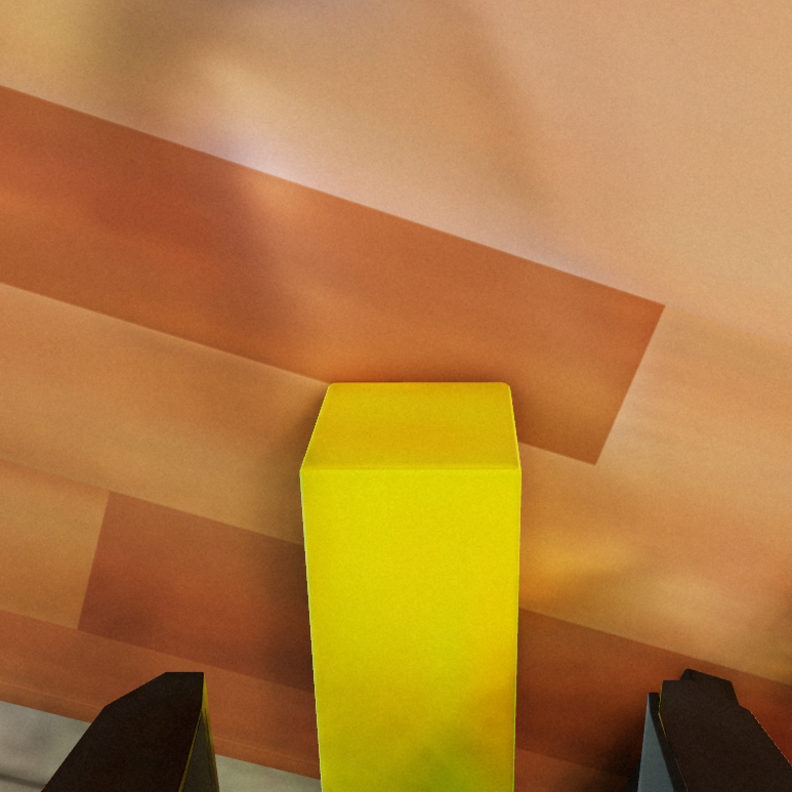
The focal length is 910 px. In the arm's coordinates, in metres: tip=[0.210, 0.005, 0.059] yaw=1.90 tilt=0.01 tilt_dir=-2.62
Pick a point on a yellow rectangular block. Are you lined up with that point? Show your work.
Yellow rectangular block: pixel (407, 554)
Spot straight below the gripper: (434, 658)
Gap right in the picture ≈ -0.003 m
Gap up in the picture ≈ 0.017 m
Picture right, in the arm's axes = (cos(yaw), sin(yaw)) = (cos(1.90), sin(1.90)) = (-0.323, 0.946)
Picture up, in the arm's axes = (-sin(yaw), cos(yaw)) = (-0.946, -0.323)
Move = gap right * picture right + gap up * picture up = -0.003 * (-0.323, 0.946) + 0.017 * (-0.946, -0.323) = (-0.015, -0.008) m
New position = tip + move = (0.210, 0.005) + (-0.015, -0.008) = (0.195, -0.003) m
Length of the move = sqrt((-0.015)^2 + (-0.008)^2) = 0.017 m
Lined up (within 0.02 m)? 0.017 < 0.02, so yes
